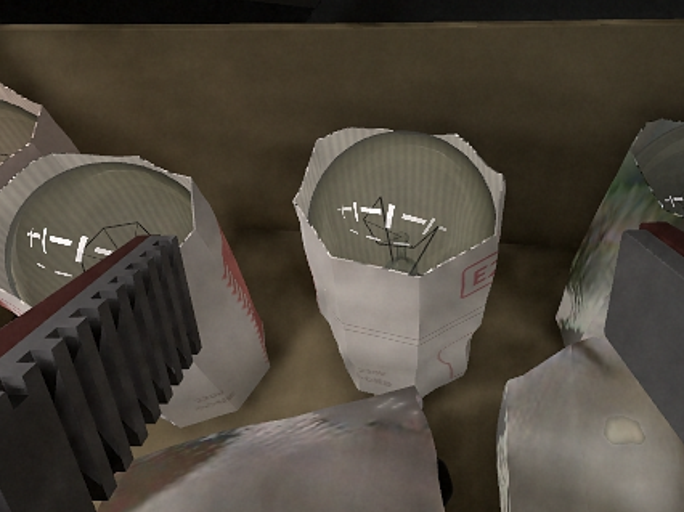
1. Are the gripper and the spot at pixel (77, 55) aligned to within 4 centimeters?
no
2. Are the gripper and the spot at pixel (190, 129) aligned to within 3.1 centimeters?
no
3. Are the gripper and the spot at pixel (394, 294) aligned to within 3 centimeters?
yes
4. The spot at pixel (77, 55) is how far from the camera?
15.3 centimeters
5. How far is it, along the gripper's heading, from the fingertips to the spot at pixel (190, 129)?
10.7 centimeters
6. The spot at pixel (394, 294) — depth?
10.8 centimeters
